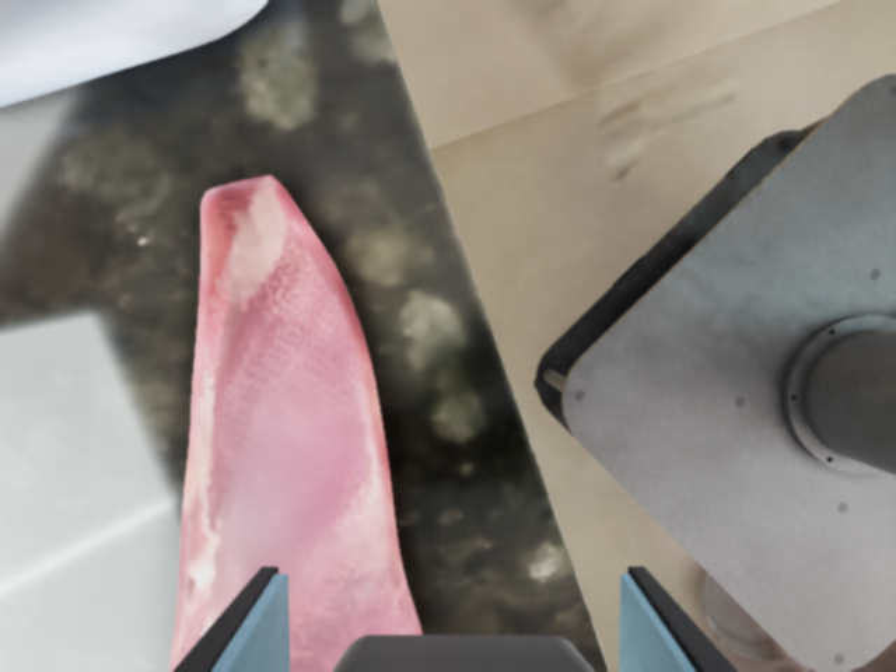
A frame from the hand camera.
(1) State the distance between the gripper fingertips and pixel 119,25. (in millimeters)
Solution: 175 millimeters
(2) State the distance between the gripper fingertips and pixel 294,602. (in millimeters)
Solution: 51 millimeters
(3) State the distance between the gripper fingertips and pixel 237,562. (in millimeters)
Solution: 67 millimeters
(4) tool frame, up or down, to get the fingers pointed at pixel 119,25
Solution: up
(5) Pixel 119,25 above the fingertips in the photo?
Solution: yes
